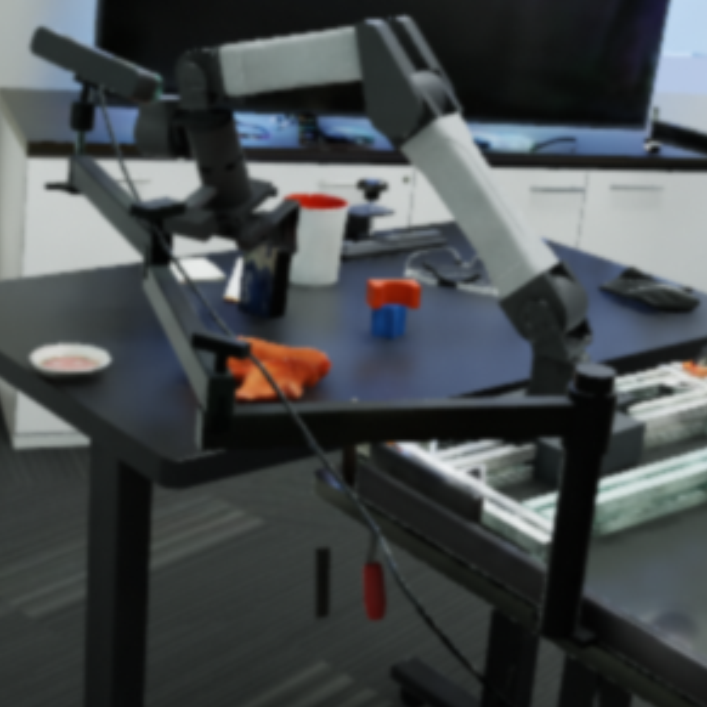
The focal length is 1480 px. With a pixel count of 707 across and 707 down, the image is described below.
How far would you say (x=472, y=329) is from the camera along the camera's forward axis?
6.169ft

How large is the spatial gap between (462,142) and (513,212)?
0.091 m

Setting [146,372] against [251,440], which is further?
[146,372]

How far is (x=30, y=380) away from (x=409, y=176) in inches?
79.98

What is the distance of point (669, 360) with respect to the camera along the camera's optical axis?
1.890 m

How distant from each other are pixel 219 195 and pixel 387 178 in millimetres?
1836

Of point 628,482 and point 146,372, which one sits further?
point 146,372

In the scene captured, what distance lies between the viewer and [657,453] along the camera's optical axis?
163.1 cm

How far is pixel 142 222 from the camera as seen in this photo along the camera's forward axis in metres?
1.319

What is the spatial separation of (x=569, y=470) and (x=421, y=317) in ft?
2.483

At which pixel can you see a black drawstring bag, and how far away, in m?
[654, 297], 2.014 m

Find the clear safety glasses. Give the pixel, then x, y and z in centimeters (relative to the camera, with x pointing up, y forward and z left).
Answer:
[440,263], at (12.8, 210.3, -12.5)

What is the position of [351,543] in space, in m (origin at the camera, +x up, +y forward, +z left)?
(-0.403, 3.160, 0.005)

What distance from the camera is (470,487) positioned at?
1.413 m

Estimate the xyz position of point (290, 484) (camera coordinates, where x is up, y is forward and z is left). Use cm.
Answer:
(-30.1, 340.9, 14.5)

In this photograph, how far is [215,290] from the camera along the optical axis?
195.2cm

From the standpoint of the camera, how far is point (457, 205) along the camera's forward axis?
155.3cm

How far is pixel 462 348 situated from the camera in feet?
5.920

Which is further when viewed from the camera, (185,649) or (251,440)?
(185,649)
